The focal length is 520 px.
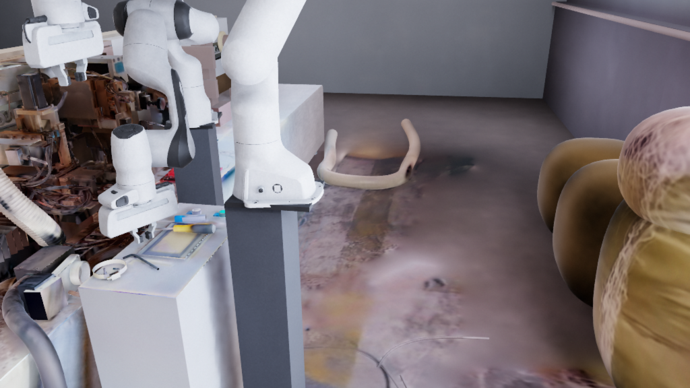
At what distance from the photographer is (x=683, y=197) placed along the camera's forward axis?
1.493 metres

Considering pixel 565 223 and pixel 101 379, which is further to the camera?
pixel 565 223

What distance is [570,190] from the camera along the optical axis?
8.074 feet

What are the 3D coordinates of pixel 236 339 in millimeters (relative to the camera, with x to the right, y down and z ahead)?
(-335, 452, 1615)

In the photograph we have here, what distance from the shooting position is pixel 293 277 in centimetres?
137.9

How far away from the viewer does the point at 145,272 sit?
1.319m

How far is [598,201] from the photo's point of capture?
223.9 centimetres

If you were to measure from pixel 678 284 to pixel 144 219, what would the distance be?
1.522m

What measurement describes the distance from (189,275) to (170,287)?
62 millimetres

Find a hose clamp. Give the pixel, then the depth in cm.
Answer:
(116, 274), 128.5 cm

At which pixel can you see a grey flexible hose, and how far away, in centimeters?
(16, 321), 134.2 centimeters

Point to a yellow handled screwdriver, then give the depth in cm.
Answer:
(207,230), 147.9 cm

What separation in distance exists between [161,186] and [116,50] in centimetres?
168.2

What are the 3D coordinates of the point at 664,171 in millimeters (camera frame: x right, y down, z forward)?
(940, -66, 1531)

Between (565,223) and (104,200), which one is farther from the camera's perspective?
(565,223)

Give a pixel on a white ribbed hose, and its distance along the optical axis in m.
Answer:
(34, 216), 1.600 m

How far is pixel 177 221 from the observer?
5.193ft

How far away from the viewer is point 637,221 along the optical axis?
1.692m

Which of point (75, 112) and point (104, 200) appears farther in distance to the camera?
point (75, 112)

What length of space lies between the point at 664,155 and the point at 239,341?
1.338 metres

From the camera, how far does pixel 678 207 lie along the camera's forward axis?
151.6cm
